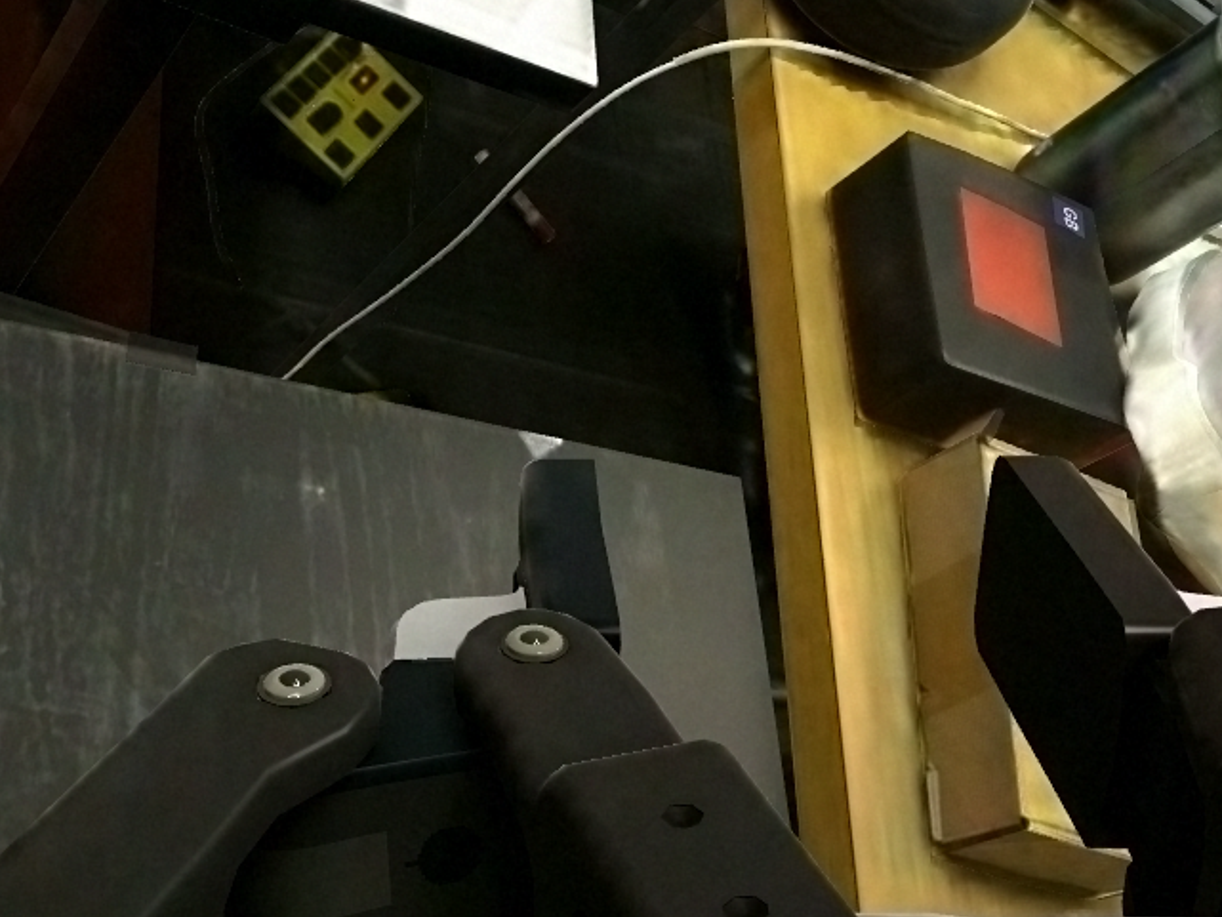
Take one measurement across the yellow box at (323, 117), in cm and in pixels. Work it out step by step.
Real size ≈ 11.8 cm
Edges: (282, 76), (367, 161)
Size in pixels = √((367 − 282)² + (161 − 76)²) = 120 px
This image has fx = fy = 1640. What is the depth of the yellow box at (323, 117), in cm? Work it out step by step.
Distance = focal length × real size ÷ size in pixels = 1640 × 11.8 ÷ 120 = 161.3 cm
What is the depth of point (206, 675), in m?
0.12
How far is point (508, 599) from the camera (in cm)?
14.1
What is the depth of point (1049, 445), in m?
0.70
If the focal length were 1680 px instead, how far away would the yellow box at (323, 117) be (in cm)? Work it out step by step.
Distance = focal length × real size ÷ size in pixels = 1680 × 11.8 ÷ 120 = 165.2 cm
